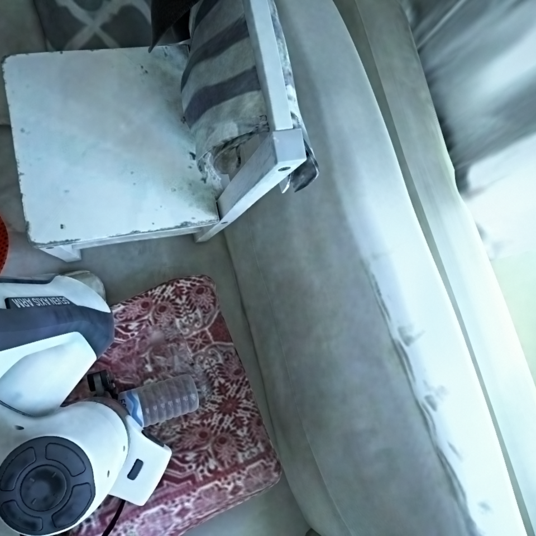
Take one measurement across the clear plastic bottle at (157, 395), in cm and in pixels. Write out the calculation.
Real span ~ 6.0 cm
Edges: (154, 382), (165, 419)
Apparent span = sqrt((165 - 154)**2 + (419 - 382)**2) = 39 px
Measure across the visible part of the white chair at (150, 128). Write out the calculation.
Real span ~ 27.6 cm
Edges: (132, 47), (176, 235)
Apparent span = sqrt((176 - 132)**2 + (235 - 47)**2) = 193 px
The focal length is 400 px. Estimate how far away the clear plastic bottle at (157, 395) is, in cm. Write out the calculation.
Depth = focal length * real span / apparent span = 400 * 6.0 / 39 = 61.5 cm
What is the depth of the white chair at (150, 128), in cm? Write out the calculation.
Depth = focal length * real span / apparent span = 400 * 27.6 / 193 = 57.2 cm
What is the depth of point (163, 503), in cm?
56.7
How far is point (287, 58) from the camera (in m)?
0.364
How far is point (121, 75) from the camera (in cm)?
56.9
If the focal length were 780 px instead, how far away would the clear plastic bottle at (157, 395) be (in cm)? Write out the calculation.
Depth = focal length * real span / apparent span = 780 * 6.0 / 39 = 120.0 cm
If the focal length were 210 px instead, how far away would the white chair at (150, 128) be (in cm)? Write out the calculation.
Depth = focal length * real span / apparent span = 210 * 27.6 / 193 = 30.0 cm
